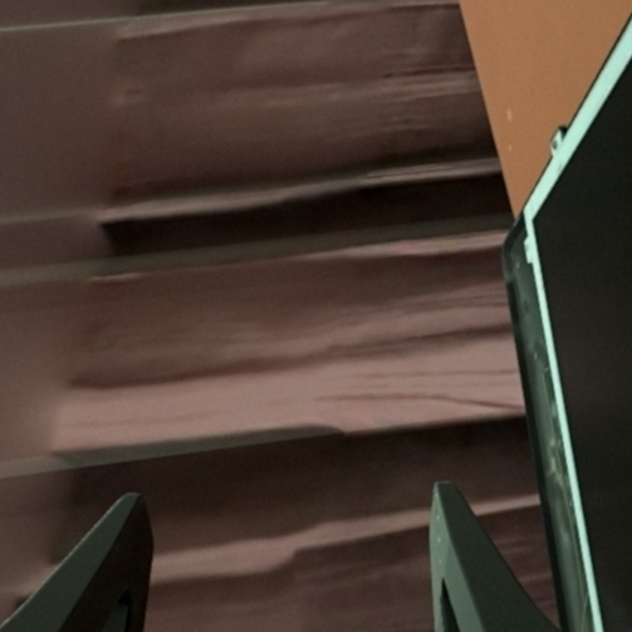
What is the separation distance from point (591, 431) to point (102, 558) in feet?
0.888

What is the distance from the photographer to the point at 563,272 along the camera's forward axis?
353 millimetres

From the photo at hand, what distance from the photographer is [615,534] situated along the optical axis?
0.315 meters

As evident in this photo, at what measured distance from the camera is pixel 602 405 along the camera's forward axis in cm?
31.7

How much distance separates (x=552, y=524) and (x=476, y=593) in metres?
0.369

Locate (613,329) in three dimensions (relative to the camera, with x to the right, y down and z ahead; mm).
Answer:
(117, 6, 299)

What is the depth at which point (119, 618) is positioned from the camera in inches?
4.77

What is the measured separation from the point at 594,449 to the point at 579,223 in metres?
0.098

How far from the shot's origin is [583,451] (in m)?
0.345

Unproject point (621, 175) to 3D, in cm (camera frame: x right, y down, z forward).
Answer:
(11.2, -5.2, 28.0)

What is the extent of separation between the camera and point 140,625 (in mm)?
127

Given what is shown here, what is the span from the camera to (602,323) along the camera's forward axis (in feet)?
1.017

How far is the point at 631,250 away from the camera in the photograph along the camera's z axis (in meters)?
0.276

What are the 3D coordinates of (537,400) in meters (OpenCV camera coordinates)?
(0.130, 0.049, 0.446)

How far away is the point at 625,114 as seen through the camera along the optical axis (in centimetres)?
27.3
